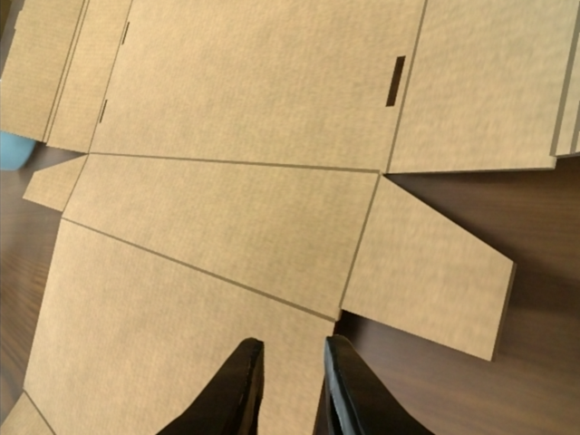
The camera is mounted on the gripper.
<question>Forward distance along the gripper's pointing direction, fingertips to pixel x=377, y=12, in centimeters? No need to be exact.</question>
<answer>15</answer>
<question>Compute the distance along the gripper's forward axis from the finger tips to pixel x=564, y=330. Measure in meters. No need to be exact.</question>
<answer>0.03</answer>
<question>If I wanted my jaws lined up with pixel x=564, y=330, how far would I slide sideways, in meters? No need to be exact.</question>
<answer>right by 0.09</answer>
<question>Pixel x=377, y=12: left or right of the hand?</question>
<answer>right</answer>
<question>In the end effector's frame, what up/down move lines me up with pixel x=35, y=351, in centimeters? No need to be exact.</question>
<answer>down by 19</answer>
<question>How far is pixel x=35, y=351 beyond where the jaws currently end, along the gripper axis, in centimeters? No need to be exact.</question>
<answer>21</answer>
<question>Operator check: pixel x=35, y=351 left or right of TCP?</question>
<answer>left</answer>
